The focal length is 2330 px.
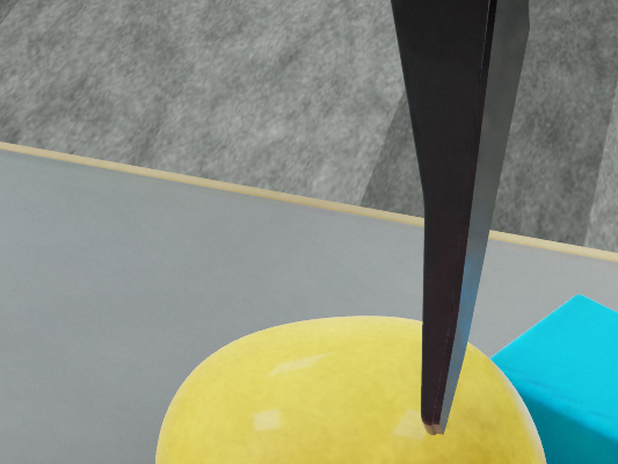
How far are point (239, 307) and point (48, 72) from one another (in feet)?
5.832

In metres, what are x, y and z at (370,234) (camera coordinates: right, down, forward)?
(0.016, 0.001, 0.603)

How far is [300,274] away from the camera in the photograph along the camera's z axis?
1.914 ft

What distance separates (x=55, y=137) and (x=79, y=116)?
1.93 inches

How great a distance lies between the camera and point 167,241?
590 mm

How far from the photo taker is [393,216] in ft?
2.022

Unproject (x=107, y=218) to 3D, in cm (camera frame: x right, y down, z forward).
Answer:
(-5.2, -0.3, 59.6)

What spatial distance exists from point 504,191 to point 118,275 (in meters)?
1.653

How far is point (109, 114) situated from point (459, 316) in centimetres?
192.5

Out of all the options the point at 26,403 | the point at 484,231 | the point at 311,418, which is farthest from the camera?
the point at 26,403

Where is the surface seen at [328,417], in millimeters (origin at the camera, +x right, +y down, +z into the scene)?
(4, 33, 421)

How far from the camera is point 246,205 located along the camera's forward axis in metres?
0.609

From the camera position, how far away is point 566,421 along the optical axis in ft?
1.567

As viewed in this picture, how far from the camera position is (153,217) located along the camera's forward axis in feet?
1.966

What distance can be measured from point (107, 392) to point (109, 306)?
3.5 cm

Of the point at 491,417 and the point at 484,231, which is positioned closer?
the point at 484,231

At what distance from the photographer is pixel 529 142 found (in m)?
2.299

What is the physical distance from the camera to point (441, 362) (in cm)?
35.2

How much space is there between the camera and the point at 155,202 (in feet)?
1.987

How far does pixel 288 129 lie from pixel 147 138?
141 millimetres

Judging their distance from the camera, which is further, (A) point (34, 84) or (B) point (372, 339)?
(A) point (34, 84)

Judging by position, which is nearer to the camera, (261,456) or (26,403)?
(261,456)

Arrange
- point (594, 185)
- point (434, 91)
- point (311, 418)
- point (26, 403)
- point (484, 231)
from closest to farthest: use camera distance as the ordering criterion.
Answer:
point (434, 91) → point (484, 231) → point (311, 418) → point (26, 403) → point (594, 185)
